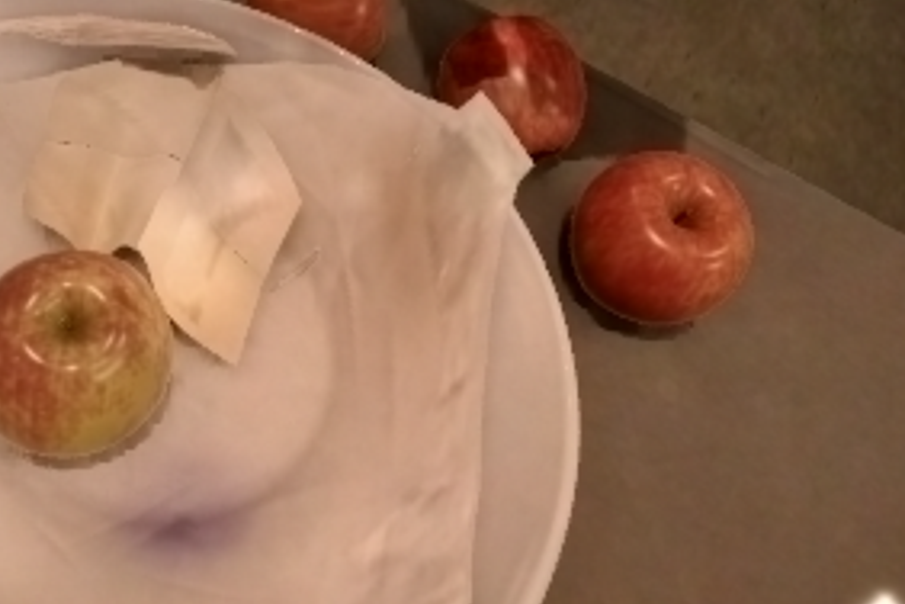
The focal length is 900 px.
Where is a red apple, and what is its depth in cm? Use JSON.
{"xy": [637, 261], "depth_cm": 41.2}
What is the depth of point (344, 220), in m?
0.41
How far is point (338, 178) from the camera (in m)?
0.41
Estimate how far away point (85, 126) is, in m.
0.39
